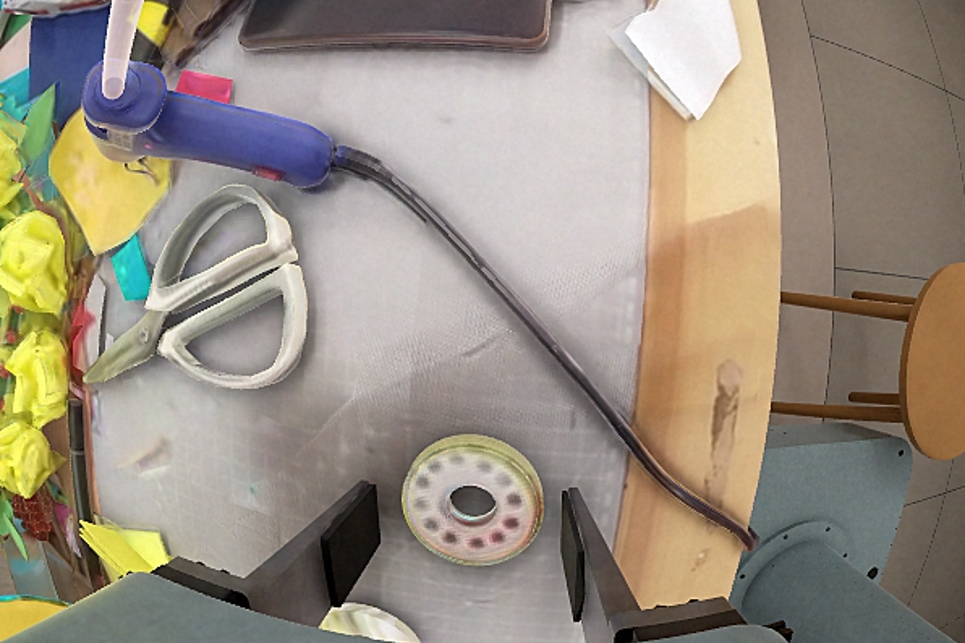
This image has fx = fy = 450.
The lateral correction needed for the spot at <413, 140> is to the left.
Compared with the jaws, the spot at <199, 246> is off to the left.
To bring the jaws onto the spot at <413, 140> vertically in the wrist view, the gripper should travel 15.8 cm up.
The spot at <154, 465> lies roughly 17.4 cm from the fingertips.
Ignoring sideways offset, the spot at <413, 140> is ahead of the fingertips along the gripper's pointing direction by 0.9 cm.
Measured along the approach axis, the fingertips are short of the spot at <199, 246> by 1.0 cm.
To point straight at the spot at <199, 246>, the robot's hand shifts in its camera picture up.
